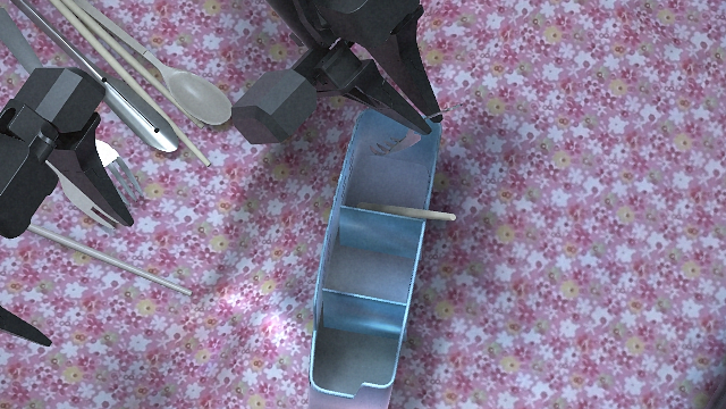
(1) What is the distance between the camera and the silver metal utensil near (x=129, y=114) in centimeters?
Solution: I'd say 199 cm.
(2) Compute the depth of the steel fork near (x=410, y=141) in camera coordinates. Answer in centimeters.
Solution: That's 181 cm.
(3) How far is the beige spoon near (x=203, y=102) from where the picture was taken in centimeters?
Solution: Looks like 200 cm.
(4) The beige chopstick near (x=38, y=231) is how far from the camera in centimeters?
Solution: That's 196 cm.
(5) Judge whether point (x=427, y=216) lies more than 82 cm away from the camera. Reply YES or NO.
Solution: YES
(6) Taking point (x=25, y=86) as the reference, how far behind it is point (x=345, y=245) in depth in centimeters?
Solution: Estimated 32 cm.
